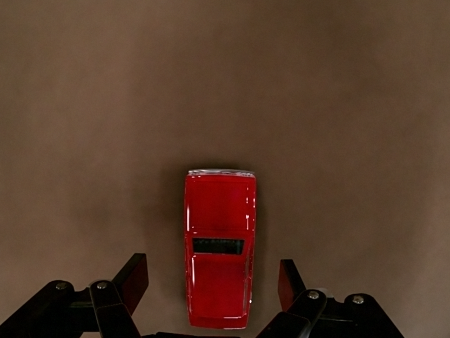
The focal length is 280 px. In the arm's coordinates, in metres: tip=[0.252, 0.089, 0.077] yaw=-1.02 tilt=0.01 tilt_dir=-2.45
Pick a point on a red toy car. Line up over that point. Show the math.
Red toy car: at (216, 199)
Going straight down, the gripper lands at: (216, 248)
Error right in the picture ≈ 0.002 m
Error up in the picture ≈ 0.039 m
Picture right, in the arm's axes = (cos(yaw), sin(yaw)) = (cos(-1.02), sin(-1.02)) = (0.523, -0.852)
Picture up, in the arm's axes = (-sin(yaw), cos(yaw)) = (0.852, 0.523)
Move = error right · picture right + error up · picture up = 0.002 · (0.523, -0.852) + 0.039 · (0.852, 0.523) = (0.034, 0.019) m
Target = tip + move = (0.252, 0.089) + (0.034, 0.019) = (0.286, 0.108) m
Distance to move = √(0.034² + 0.019²) = 0.039 m
Lined up already (within 0.02 m)? 0.039 ≥ 0.02, so no
